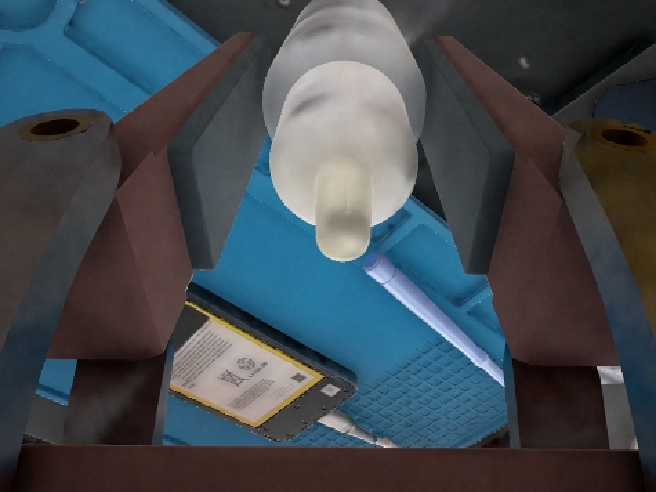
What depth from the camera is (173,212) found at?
0.06 metres

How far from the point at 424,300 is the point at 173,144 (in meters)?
0.17

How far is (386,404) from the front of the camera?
28.0 cm

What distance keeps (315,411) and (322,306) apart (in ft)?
0.25

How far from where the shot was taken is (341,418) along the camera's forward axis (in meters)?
0.28

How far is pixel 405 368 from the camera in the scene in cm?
25.7

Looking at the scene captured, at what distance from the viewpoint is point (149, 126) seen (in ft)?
0.18

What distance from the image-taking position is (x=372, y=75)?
0.08m

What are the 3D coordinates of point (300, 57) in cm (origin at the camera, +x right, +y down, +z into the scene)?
(-0.5, -3.7, 8.3)

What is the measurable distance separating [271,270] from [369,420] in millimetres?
133

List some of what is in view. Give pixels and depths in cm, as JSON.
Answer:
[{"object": "open black phone", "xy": [265, 368], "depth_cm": 24.7}, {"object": "light purple-blue screwdriver", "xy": [384, 277], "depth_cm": 19.7}]

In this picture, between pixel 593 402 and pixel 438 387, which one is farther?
pixel 438 387

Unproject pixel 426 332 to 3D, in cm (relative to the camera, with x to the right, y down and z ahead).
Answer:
(5.3, 4.4, 23.9)

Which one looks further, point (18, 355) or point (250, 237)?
point (250, 237)

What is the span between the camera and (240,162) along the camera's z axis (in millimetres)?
76

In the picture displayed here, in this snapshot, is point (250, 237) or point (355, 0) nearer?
point (355, 0)

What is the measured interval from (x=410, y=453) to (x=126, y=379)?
4.1 cm

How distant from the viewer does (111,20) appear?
0.15m
